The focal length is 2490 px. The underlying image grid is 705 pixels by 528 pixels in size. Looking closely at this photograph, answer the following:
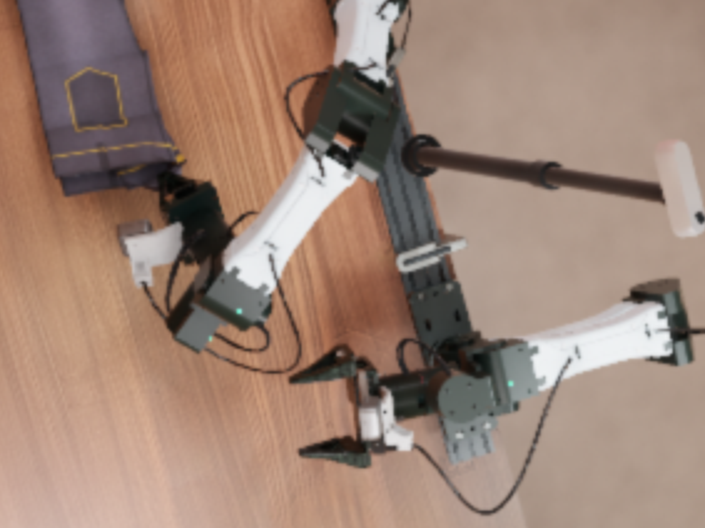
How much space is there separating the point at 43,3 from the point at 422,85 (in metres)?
1.06

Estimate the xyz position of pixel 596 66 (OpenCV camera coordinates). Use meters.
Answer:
(0.390, -0.317, 4.019)

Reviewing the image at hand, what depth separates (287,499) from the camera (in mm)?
3153

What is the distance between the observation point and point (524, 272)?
4011mm

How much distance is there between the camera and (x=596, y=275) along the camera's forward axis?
4.05m

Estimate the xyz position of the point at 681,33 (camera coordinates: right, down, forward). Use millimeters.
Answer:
(529, -371, 4056)

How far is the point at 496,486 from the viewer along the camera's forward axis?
323.2 centimetres

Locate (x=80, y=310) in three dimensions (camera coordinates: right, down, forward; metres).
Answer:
(-0.335, 0.057, 3.058)

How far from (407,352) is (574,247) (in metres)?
0.91

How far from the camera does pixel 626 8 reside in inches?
158.51

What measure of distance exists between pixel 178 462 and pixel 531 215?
3.548ft

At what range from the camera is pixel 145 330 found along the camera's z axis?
10.117 ft

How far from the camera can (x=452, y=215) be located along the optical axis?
396.9 cm

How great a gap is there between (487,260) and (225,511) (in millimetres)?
991

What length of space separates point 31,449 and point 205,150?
0.43m

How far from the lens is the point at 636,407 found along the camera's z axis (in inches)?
160.81

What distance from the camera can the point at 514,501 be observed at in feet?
10.63
